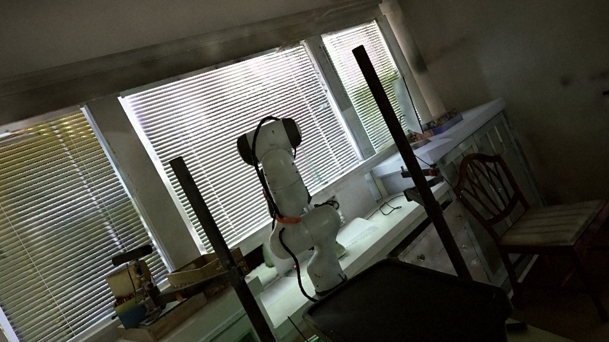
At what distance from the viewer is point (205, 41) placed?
221.1cm

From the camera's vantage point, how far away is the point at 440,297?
3.215ft

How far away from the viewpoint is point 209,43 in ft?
7.310

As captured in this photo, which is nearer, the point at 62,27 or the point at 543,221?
the point at 62,27

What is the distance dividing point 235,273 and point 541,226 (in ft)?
6.205

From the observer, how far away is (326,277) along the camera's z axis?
137.2cm

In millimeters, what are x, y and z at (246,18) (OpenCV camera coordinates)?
(-336, -882, 2432)

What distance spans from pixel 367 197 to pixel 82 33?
1773 millimetres

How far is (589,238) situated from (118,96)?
2.389 meters

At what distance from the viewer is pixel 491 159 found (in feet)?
8.524

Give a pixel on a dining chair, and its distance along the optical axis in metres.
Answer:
(560, 237), 2.075 metres

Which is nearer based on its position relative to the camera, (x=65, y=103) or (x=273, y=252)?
(x=273, y=252)

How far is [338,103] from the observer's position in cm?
269.0

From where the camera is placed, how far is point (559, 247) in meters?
2.068

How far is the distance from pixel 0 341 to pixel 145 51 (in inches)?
50.79

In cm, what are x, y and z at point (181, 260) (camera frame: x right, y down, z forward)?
(-55.1, 40.3, 191.0)

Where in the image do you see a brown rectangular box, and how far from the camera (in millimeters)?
[186,311], 1520 millimeters

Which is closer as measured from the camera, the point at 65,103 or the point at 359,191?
the point at 65,103

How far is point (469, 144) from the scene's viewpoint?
8.972 feet
